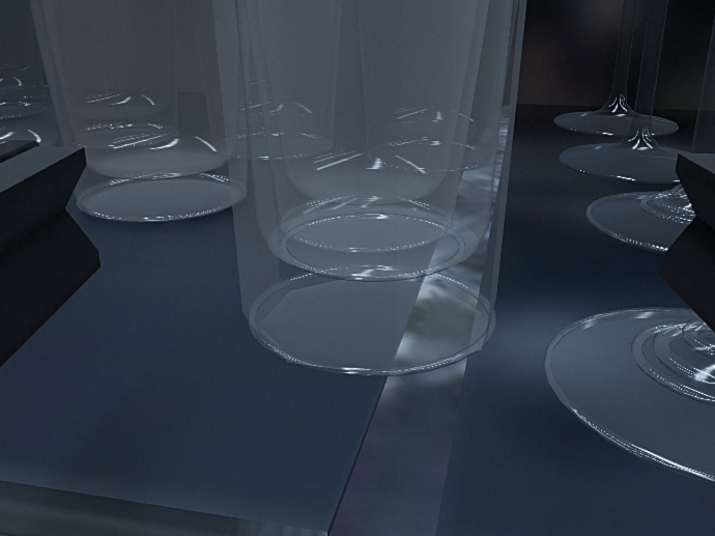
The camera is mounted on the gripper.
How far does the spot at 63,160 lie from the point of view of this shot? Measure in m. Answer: 0.105 m
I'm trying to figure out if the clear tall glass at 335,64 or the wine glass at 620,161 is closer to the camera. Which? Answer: The clear tall glass
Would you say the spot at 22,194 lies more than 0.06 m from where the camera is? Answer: Yes
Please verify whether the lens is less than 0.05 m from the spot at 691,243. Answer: No
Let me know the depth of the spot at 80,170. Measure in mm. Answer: 111 mm
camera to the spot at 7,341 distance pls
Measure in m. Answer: 0.090 m
